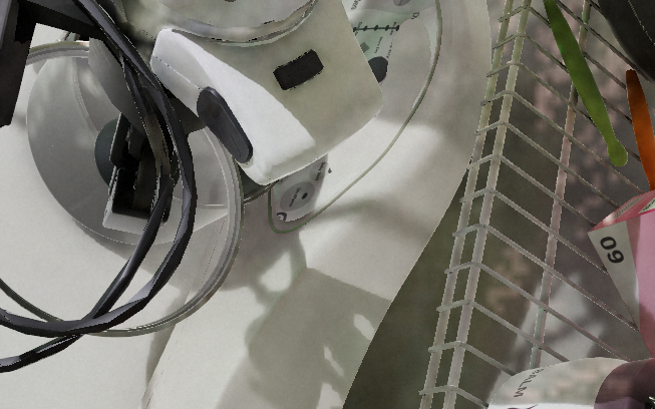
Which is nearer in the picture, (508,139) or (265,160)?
(265,160)

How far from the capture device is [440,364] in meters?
1.033

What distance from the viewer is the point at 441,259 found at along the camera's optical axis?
3.738ft

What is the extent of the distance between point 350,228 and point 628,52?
244mm

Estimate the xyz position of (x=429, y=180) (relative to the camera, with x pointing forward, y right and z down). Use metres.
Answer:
(0.753, 0.085, -0.020)

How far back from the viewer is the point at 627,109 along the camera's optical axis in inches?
39.49

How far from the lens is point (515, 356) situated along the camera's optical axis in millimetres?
943

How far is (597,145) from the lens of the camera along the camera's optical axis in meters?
1.012

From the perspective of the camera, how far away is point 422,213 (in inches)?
29.67

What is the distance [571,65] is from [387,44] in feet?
0.824

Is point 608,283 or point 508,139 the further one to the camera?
point 508,139

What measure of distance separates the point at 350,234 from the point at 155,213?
14.71 inches

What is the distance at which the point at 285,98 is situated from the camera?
13.51 inches

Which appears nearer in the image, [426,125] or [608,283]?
[426,125]

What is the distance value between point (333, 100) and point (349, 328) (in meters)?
0.394

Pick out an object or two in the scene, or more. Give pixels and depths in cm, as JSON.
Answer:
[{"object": "orange utensil", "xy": [649, 144], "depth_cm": 63.4}, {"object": "green utensil", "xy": [584, 75], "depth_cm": 61.4}]

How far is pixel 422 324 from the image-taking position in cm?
110.1

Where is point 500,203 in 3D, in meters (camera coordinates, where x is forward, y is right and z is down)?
(1.101, 0.209, -0.001)
